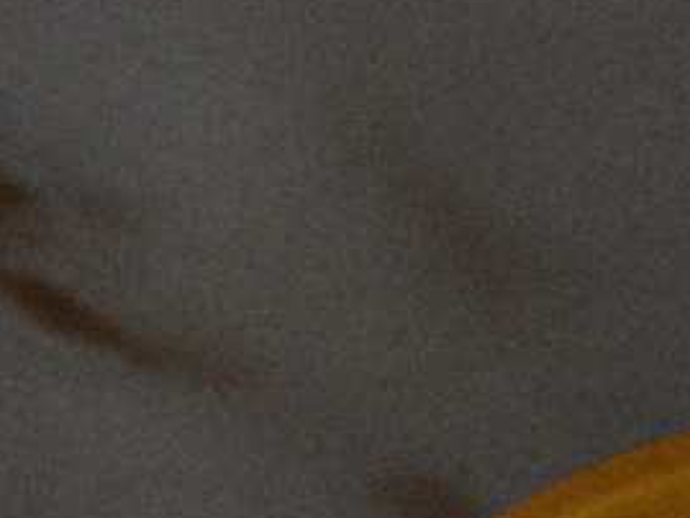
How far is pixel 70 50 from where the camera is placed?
0.14 metres

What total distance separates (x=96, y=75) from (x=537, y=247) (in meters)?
0.04

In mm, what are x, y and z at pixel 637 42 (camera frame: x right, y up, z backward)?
(25, 19, -133)

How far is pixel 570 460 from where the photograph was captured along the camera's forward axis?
16.3 centimetres

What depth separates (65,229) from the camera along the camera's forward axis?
5.79 inches

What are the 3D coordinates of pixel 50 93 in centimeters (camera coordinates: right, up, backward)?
(-2.6, 1.5, -13.8)

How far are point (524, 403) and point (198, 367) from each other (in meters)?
0.03

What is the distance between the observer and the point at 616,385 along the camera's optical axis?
157 millimetres

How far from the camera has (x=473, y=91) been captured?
0.449ft

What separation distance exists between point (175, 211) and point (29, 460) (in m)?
0.04

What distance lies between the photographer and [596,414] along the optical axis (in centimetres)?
15.9

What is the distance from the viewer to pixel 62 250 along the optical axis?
0.15 metres

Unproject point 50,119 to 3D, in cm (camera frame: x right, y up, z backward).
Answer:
(-2.6, 1.2, -14.0)

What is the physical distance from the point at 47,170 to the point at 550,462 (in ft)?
0.20

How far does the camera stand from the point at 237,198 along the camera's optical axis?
5.69 inches

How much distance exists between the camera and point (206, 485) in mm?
167
